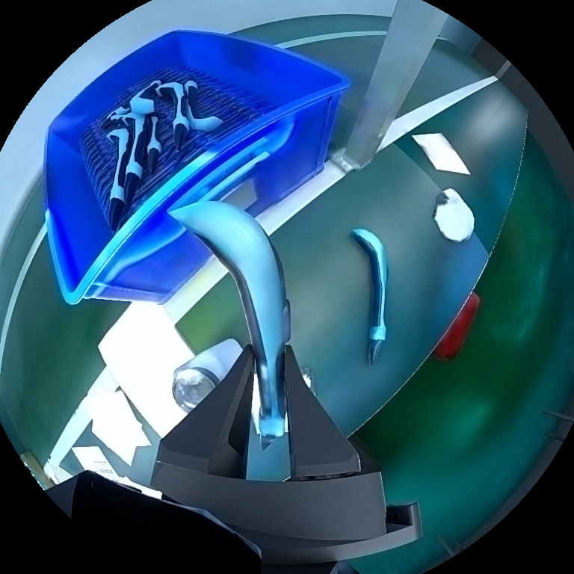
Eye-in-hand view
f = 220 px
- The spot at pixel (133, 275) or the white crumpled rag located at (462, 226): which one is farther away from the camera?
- the white crumpled rag located at (462, 226)
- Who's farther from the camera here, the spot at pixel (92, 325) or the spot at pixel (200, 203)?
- the spot at pixel (92, 325)
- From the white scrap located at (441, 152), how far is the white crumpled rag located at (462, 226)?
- approx. 193 millimetres
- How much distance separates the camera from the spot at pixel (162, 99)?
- approx. 243 millimetres
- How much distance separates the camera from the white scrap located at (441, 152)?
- approx. 335 millimetres
